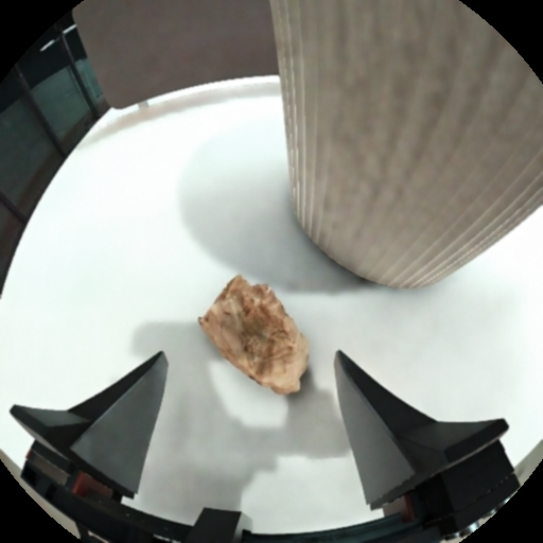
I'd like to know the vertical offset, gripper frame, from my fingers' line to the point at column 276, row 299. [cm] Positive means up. 2.1
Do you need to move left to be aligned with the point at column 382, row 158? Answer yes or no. No
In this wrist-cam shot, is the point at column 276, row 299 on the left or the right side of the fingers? right
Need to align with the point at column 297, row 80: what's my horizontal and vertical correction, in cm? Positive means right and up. [2.4, 13.4]
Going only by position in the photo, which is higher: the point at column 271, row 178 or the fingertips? The point at column 271, row 178
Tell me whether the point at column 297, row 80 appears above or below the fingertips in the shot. Above
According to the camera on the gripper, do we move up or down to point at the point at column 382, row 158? up
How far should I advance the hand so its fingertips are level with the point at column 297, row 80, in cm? 2.5
